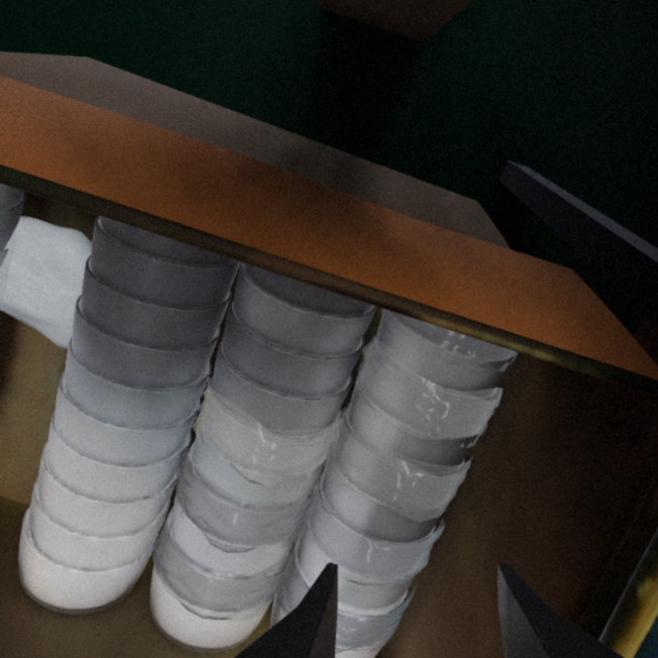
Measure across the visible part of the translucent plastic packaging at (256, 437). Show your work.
True span ~ 11.5 cm
Opposite edges: (195, 419), (326, 458)
Span in the image = sqrt((326 - 195)**2 + (458 - 419)**2) = 137 px
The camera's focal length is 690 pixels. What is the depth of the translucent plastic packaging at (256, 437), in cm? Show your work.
Depth = focal length * true span / span in the image = 690 * 11.5 / 137 = 57.9 cm
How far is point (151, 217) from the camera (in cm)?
32.9
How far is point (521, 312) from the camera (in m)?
0.389
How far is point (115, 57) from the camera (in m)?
0.899
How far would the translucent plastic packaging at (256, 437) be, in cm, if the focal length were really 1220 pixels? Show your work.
Depth = focal length * true span / span in the image = 1220 * 11.5 / 137 = 102.4 cm
